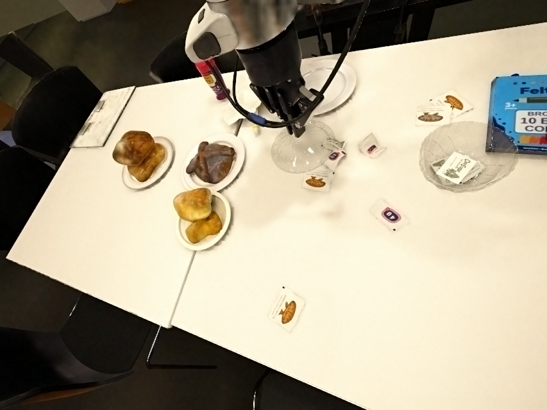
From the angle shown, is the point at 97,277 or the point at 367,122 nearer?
the point at 367,122

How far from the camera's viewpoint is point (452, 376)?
0.329 metres

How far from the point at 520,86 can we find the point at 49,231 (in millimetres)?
1245

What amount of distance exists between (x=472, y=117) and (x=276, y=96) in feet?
1.284

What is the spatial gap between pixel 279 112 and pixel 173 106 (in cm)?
57.8

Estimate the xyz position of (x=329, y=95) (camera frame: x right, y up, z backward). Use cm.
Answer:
(13.7, 27.3, -59.1)

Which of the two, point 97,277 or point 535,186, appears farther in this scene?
point 97,277

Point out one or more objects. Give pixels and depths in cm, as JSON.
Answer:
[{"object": "small wrapped packet", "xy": [382, 214], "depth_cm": 43.8}, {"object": "sugar packet", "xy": [454, 170], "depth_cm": 42.0}, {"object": "clear bowl", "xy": [501, 152], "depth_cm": 39.1}, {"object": "clear lid", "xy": [324, 142], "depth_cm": 42.7}]

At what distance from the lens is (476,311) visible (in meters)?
0.350

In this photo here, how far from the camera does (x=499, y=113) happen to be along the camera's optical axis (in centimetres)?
43.6

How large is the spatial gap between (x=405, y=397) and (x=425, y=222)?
0.858 ft

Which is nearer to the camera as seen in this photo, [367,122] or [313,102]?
[313,102]

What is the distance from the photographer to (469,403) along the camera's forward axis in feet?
1.032

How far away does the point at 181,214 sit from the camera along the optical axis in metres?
0.504

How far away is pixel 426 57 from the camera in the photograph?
21.77 inches

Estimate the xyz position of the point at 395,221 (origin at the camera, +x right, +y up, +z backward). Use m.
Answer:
(0.215, -0.030, -0.427)

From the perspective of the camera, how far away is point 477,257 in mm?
375

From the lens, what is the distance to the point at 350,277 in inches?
16.27
